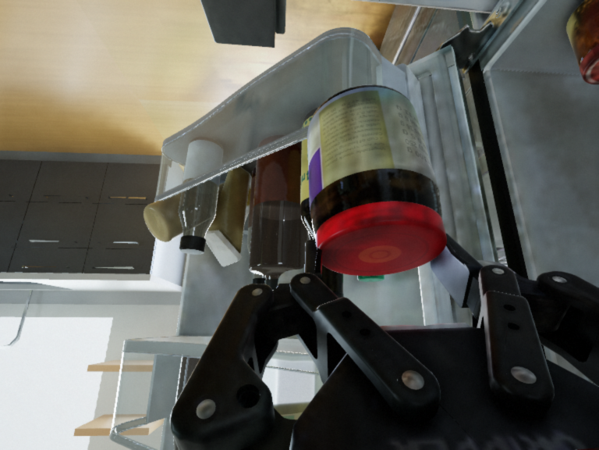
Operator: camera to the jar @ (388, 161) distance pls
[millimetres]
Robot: Approximately 138 mm.
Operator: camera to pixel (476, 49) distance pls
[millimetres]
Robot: Approximately 369 mm.
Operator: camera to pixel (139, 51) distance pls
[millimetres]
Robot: Approximately 1363 mm.
